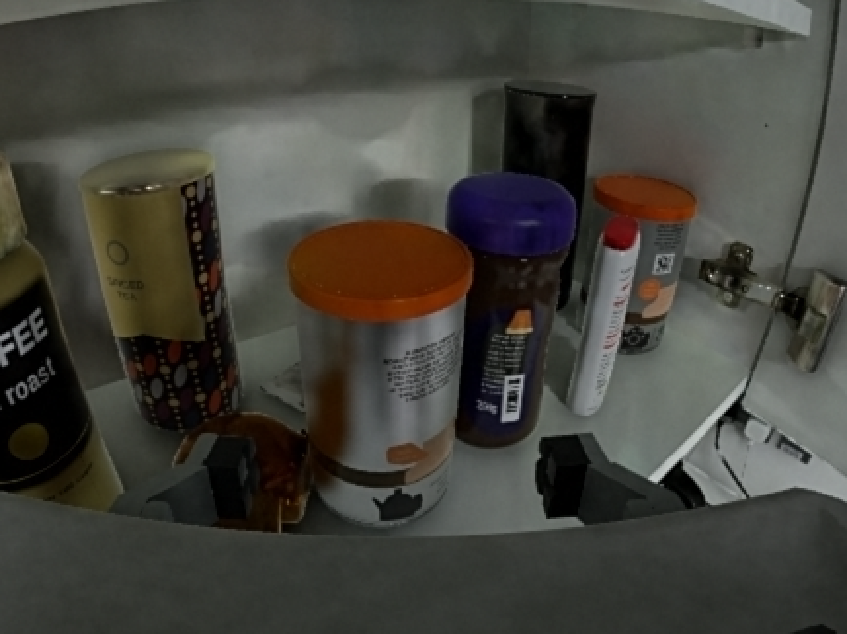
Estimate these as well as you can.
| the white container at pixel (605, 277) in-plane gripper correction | Right: 11.4 centimeters; up: 0.7 centimeters. |
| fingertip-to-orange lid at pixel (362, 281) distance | 7.6 centimeters. |
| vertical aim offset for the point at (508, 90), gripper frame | Up: 10.7 centimeters. |
